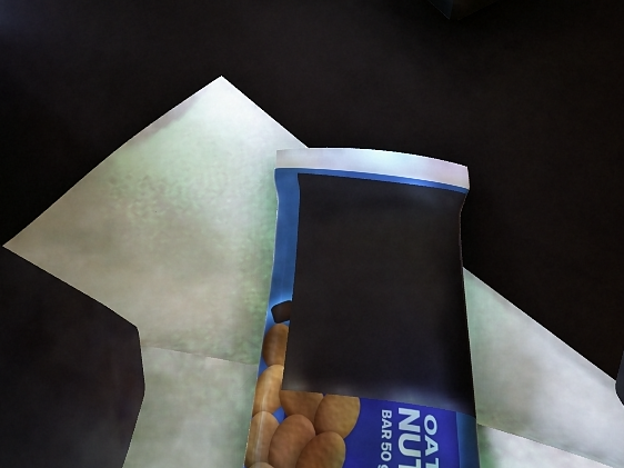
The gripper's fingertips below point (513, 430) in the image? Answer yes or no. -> No
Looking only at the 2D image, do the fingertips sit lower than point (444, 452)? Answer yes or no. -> No
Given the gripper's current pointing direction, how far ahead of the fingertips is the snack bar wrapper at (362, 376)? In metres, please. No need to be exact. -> Roughly 0.03 metres
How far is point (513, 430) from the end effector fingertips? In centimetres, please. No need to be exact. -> Roughly 6 centimetres
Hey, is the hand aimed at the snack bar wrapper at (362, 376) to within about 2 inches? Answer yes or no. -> Yes
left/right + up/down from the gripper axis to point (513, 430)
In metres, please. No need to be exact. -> Right: 0.03 metres, then down: 0.04 metres
